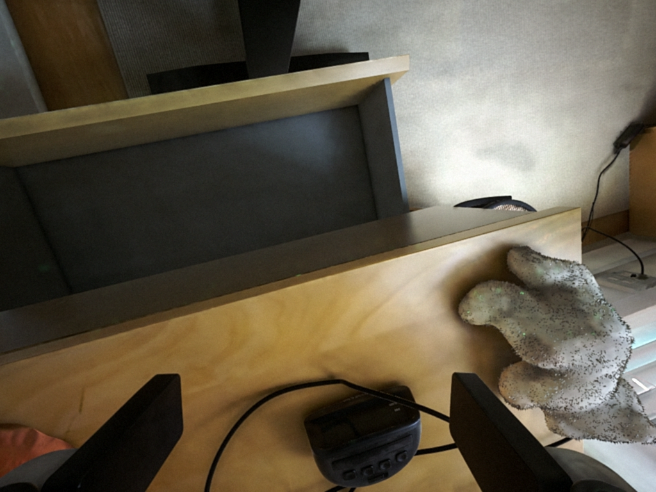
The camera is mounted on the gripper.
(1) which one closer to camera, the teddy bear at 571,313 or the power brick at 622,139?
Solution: The teddy bear.
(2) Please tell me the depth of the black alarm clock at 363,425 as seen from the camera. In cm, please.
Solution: 23.9 cm.
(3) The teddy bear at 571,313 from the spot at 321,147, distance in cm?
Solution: 56.3 cm.
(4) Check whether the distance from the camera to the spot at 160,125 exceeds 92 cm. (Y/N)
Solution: N.
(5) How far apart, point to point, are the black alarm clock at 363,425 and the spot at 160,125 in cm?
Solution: 55.2 cm.
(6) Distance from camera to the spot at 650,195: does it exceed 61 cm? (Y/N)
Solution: Y.
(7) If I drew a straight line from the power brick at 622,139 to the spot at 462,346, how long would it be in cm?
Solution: 147.5 cm.
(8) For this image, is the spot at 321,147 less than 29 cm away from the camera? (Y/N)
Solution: N.
